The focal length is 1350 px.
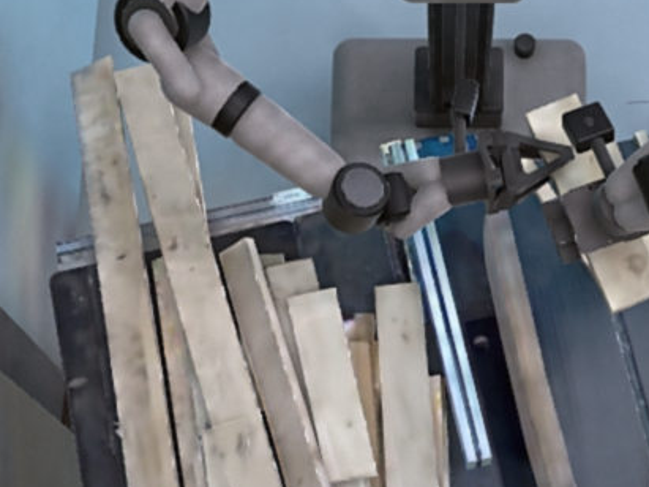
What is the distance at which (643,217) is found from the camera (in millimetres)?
1265

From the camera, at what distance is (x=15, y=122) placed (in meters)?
2.27

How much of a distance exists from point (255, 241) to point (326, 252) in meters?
0.10

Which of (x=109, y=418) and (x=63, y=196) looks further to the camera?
(x=63, y=196)

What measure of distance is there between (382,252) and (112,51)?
3.888 ft

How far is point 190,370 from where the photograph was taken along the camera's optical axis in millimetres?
1716

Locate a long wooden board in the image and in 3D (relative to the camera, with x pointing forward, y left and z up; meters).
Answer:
(144, 475), at (1.693, 0.225, -0.289)

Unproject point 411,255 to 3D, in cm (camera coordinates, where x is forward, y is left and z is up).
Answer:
(176.2, -11.4, -1.5)

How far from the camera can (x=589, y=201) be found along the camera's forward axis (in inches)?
53.07

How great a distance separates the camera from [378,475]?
1.67 metres

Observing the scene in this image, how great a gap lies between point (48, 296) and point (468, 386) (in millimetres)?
1070

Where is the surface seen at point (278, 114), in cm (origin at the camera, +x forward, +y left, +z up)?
(144.8, 4.9, 13.8)

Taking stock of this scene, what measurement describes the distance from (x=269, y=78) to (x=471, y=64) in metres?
0.62

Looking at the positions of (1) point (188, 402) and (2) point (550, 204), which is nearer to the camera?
(2) point (550, 204)

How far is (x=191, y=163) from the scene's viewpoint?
1800mm

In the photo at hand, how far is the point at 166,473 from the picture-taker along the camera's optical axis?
1.69m

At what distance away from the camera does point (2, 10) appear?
2.21 metres

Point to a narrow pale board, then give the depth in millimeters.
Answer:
(240, 279), 1736 millimeters

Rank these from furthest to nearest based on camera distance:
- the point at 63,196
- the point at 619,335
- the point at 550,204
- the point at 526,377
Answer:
the point at 63,196, the point at 619,335, the point at 526,377, the point at 550,204

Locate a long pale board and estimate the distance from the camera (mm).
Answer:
[223,443], 1664 mm
